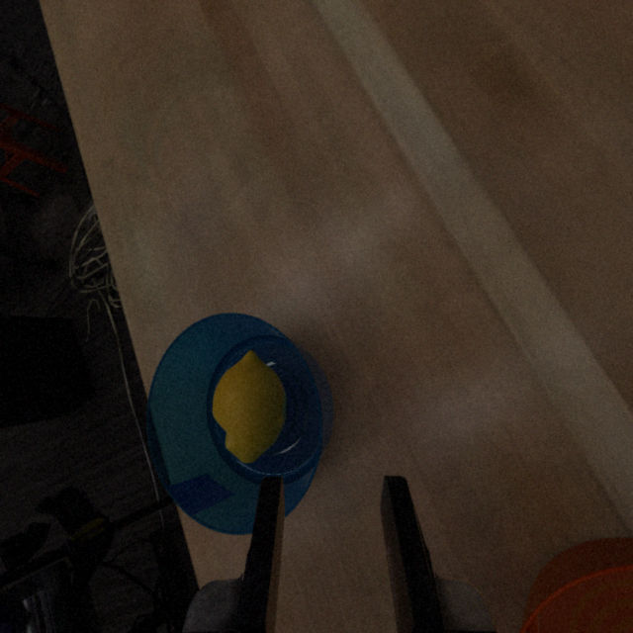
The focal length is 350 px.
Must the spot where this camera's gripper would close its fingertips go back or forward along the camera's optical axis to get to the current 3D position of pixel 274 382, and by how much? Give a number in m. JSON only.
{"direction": "forward", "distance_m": 0.094}

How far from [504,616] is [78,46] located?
598 millimetres

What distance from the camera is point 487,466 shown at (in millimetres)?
184

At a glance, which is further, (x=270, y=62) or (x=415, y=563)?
(x=270, y=62)

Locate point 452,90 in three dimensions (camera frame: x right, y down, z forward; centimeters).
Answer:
(8.2, -13.6, 21.0)

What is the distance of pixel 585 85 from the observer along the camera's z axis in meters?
0.182

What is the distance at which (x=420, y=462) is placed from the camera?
197 millimetres

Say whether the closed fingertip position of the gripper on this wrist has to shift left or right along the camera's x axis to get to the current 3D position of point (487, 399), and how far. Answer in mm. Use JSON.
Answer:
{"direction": "right", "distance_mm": 86}

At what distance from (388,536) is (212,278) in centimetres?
21.7

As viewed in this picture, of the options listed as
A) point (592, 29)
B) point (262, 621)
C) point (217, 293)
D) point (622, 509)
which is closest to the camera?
point (262, 621)

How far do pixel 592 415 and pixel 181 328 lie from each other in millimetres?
267

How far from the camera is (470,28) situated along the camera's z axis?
20.9 cm

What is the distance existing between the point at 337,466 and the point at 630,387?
0.510 ft

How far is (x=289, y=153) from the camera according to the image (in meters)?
0.253

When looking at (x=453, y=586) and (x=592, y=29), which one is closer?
(x=453, y=586)

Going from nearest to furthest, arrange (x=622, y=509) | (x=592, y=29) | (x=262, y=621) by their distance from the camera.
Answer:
(x=262, y=621)
(x=622, y=509)
(x=592, y=29)

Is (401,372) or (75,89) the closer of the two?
(401,372)

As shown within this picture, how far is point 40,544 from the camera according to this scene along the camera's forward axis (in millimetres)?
591

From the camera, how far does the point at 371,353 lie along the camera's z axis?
0.214 meters

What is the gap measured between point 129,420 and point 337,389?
1.712 metres

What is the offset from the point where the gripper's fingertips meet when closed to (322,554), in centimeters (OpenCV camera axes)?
(-0.1, 8.8, 9.9)

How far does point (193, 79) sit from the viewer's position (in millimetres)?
301

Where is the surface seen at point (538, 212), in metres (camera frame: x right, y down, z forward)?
(0.118, -0.055, 0.185)

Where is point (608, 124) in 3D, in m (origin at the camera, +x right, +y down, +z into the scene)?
(0.148, -0.097, 0.177)

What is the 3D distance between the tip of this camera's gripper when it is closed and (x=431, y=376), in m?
0.106

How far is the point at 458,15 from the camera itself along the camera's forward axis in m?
0.213

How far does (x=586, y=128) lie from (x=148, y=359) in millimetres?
327
